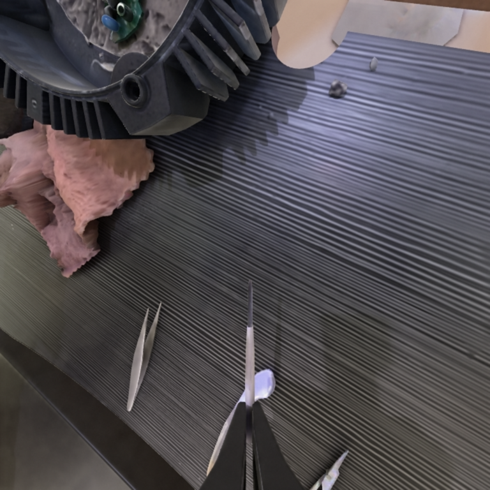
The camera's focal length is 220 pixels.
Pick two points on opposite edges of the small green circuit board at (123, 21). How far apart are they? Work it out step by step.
Actual size: about 1.8 cm
Edge pixels: (102, 21), (141, 21)
Size in the image = 141 - 102 = 39 px
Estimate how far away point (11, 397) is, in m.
0.275
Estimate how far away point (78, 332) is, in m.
0.207
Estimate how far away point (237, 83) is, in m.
0.105
